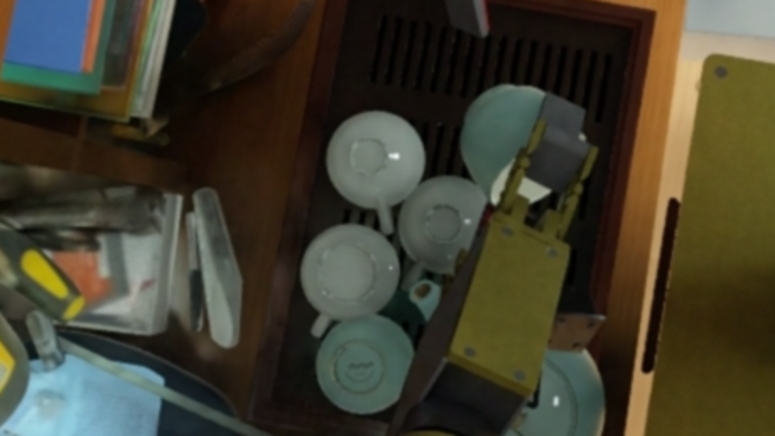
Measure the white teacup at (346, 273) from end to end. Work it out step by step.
True span ≈ 6.3 cm
Opposite edges: (304, 290), (396, 254)
Span in pixels = √((396 - 304)² + (290 - 254)²) = 99 px
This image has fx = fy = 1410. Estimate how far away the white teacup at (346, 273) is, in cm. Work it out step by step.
Distance from the camera = focal length · true span / span in pixels = 1410 · 6.3 / 99 = 89.7 cm
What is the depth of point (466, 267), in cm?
64.9
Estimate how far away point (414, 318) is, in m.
0.93
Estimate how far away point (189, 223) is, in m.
0.98
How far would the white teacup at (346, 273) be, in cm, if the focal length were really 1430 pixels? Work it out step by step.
Distance from the camera = focal length · true span / span in pixels = 1430 · 6.3 / 99 = 91.0 cm
